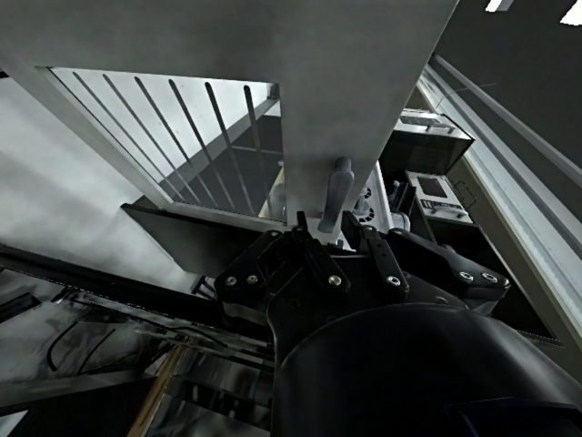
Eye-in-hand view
Seen from the camera, the microwave door at x=442, y=202 lies at a depth of 60.6 cm.
Seen from the camera, the toy cooker at x=411, y=193 lies at a depth of 45.4 cm.
Seen from the camera, the white door at x=412, y=121 lies at a depth of 72.5 cm.
Seen from the camera, the point at x=424, y=56 lies at a depth of 8.4 cm.
Seen from the camera, the point at x=320, y=32 lies at a depth of 8.5 cm.
Seen from the camera, the point at x=141, y=215 lies at a depth of 33.6 cm.
Comparing the point at x=125, y=20 and the point at x=29, y=190, the more distant object is the point at x=29, y=190.
In this image, the depth of the point at x=58, y=262 is roughly 18.5 cm.
